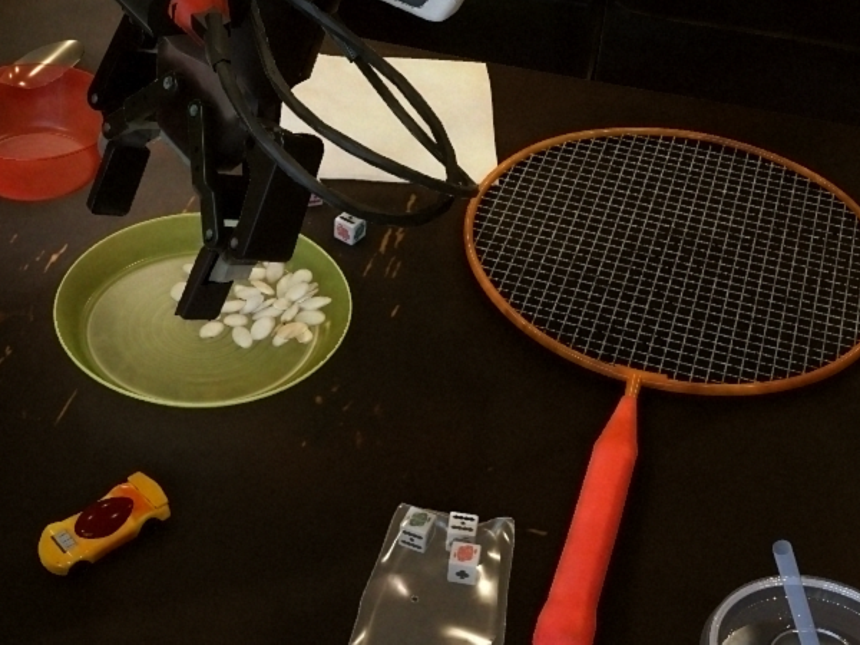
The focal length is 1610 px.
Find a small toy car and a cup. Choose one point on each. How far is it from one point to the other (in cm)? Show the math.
Small toy car: pixel (68, 541), depth ≈ 86.1 cm
Cup: pixel (806, 625), depth ≈ 63.6 cm
Gap in the image plane ≈ 34.4 cm
Depth gap = 86.1 - 63.6 = 22.5 cm
Straight-line distance = √(gap in the image plane² + depth gap²) = √(34.4² + 22.5²) = 41.1 cm
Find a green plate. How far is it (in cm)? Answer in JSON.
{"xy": [109, 290], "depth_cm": 104.5}
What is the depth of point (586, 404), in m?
0.99
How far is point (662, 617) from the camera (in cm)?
86.5
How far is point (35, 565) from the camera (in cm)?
86.2
